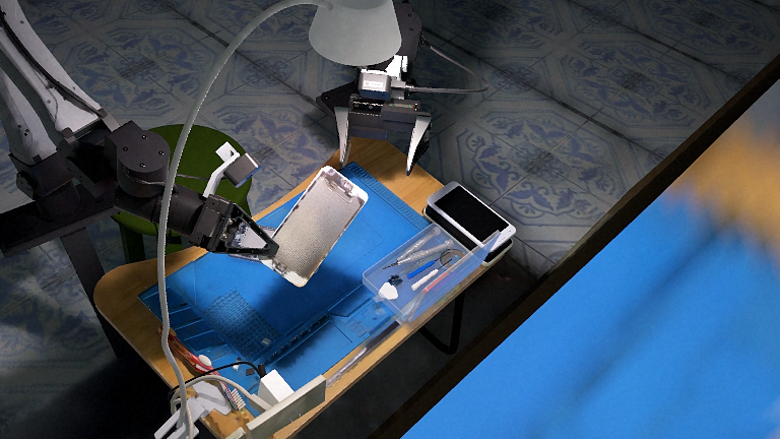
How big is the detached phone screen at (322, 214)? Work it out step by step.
True size ≈ 15.2 cm
Opposite edges: (278, 274), (348, 179)
Apparent size = sqrt((348 - 278)^2 + (274 - 179)^2) = 118 px
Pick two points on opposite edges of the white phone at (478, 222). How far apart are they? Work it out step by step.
True size ≈ 15.2 cm
Opposite edges: (437, 190), (504, 242)
Apparent size = sqrt((504 - 437)^2 + (242 - 190)^2) = 85 px
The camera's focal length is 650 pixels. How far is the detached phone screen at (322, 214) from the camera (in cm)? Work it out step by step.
Depth = focal length * true size / apparent size = 650 * 15.2 / 118 = 83.7 cm
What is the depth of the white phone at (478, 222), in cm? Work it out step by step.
Depth = focal length * true size / apparent size = 650 * 15.2 / 85 = 116.2 cm
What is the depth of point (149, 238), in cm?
164.1
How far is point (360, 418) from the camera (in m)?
1.360
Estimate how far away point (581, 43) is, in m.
2.356
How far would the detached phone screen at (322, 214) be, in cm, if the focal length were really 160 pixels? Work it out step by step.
Depth = focal length * true size / apparent size = 160 * 15.2 / 118 = 20.6 cm
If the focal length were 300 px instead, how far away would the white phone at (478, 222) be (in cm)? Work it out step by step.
Depth = focal length * true size / apparent size = 300 * 15.2 / 85 = 53.6 cm
